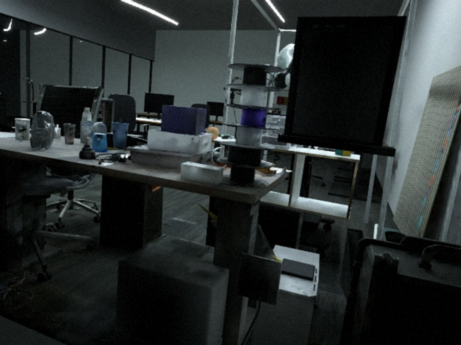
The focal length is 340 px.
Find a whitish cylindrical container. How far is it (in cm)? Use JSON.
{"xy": [21, 125], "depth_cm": 179.0}
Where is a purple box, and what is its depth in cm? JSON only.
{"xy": [178, 118], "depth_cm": 141.4}
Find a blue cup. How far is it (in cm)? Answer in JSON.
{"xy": [118, 133], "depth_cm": 176.8}
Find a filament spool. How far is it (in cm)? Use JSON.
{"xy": [253, 118], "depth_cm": 119.4}
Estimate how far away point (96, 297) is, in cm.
179.7
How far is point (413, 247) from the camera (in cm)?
110.8
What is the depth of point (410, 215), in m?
2.500
